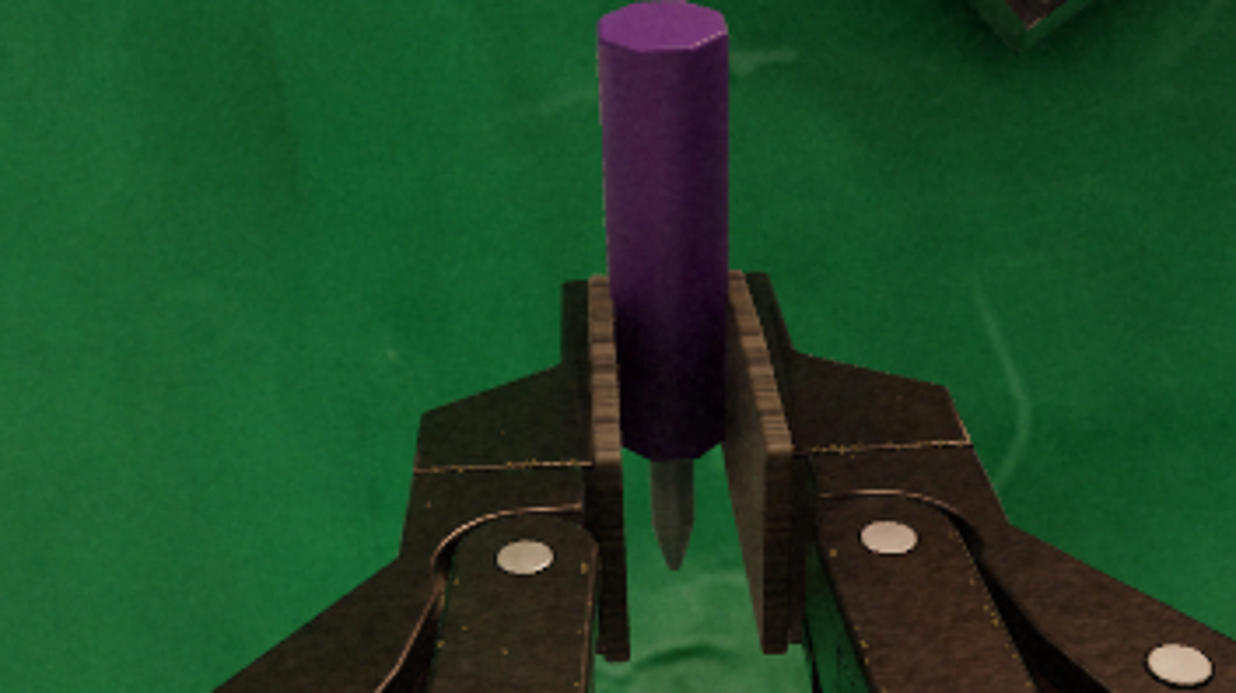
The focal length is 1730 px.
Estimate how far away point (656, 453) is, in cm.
16.5
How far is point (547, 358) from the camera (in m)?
0.314
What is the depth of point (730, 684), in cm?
30.2
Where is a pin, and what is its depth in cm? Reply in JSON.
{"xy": [670, 50], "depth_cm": 14.2}
